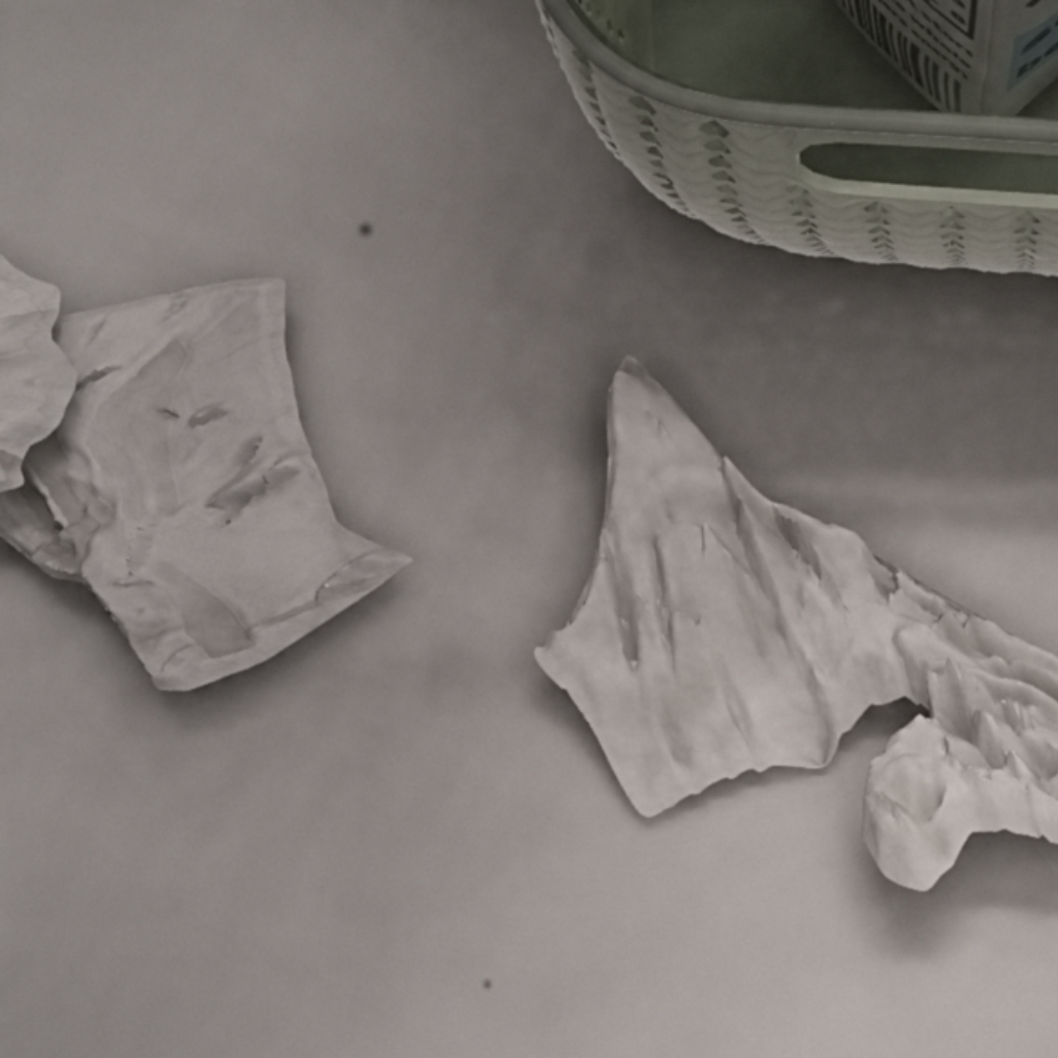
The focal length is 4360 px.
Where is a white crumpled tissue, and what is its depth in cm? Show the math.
Pixel: (120, 491)
Edge pixels: (22, 552), (301, 425)
Size in pixels = sqrt((301 - 22)^2 + (552 - 425)^2) = 307 px
Actual size ≈ 4.6 cm
Distance from the camera = focal length * actual size / size in pixels = 4360 * 4.6 / 307 = 65.3 cm
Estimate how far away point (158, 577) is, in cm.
64.6
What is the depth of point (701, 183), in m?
0.608
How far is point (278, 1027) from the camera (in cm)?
64.1
